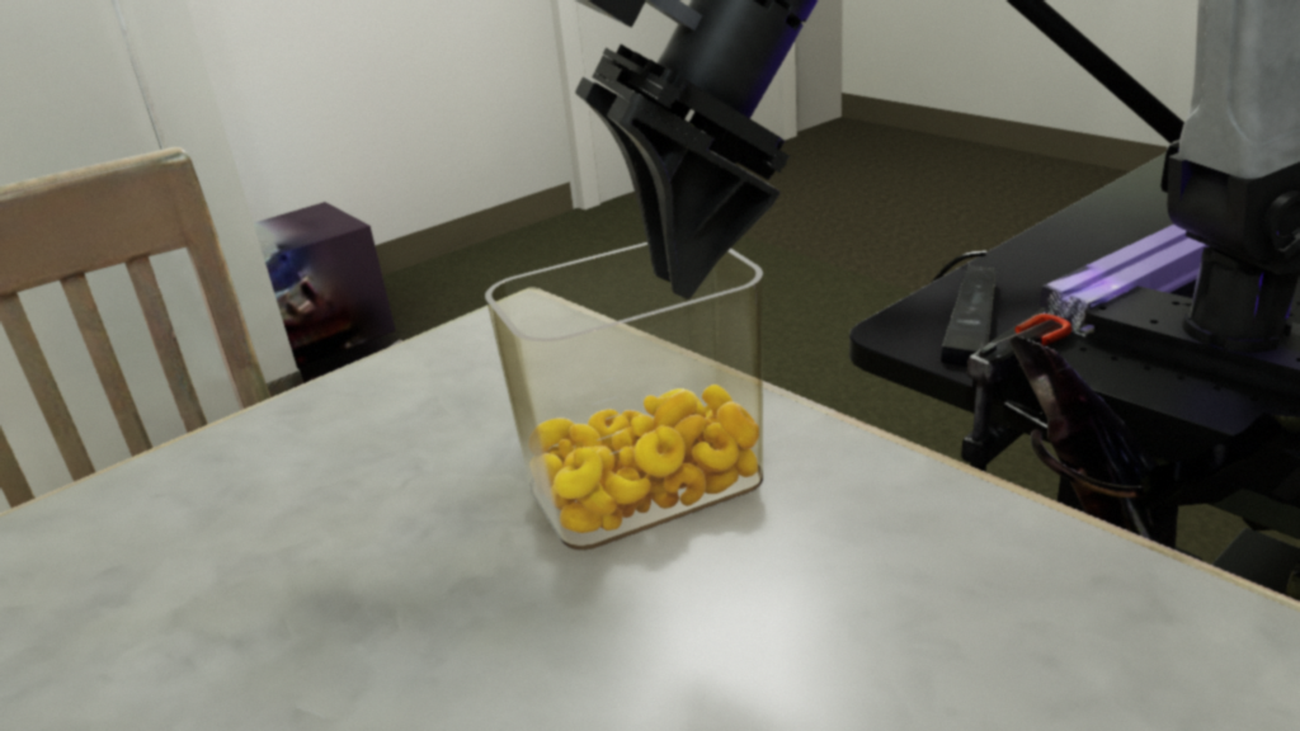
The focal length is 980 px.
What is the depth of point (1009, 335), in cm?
80.2
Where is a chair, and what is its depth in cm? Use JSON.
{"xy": [119, 221], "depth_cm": 103.0}
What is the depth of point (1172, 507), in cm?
70.0
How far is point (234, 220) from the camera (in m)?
2.12
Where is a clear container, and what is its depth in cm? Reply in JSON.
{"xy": [626, 429], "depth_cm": 58.4}
